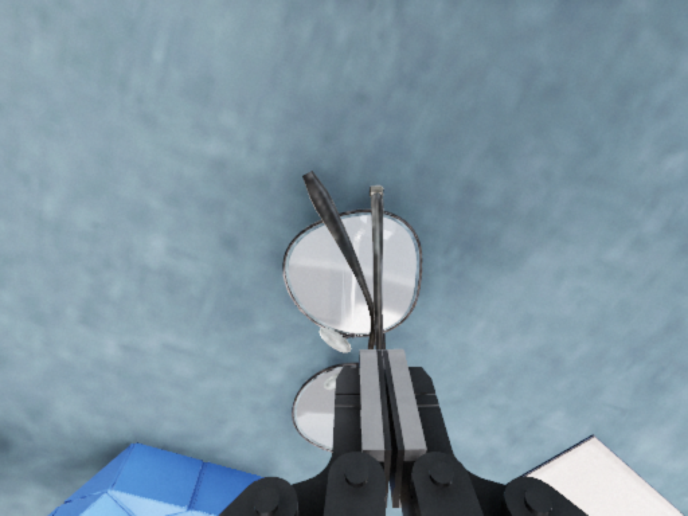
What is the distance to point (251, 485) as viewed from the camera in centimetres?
8.5

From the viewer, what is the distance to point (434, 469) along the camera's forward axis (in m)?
0.087

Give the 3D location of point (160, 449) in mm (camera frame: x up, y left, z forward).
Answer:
(-89, 86, 193)

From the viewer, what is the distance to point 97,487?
17.4cm

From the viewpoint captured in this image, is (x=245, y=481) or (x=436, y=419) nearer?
(x=436, y=419)

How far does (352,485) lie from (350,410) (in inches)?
0.98

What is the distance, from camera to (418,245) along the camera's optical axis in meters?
0.140

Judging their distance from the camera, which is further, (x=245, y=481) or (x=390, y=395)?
(x=245, y=481)

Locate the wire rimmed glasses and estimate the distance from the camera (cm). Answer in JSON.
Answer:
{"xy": [344, 251], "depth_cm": 13.1}

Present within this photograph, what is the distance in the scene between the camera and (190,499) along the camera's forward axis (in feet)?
0.592

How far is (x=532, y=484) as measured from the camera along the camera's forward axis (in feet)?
0.280

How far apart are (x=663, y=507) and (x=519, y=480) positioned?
0.201 meters

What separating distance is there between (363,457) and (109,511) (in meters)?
0.143

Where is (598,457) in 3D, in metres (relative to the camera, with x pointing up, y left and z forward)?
(-0.095, -0.121, 0.197)

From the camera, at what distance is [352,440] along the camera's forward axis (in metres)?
0.101

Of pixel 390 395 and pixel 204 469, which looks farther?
pixel 204 469

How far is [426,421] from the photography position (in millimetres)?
106
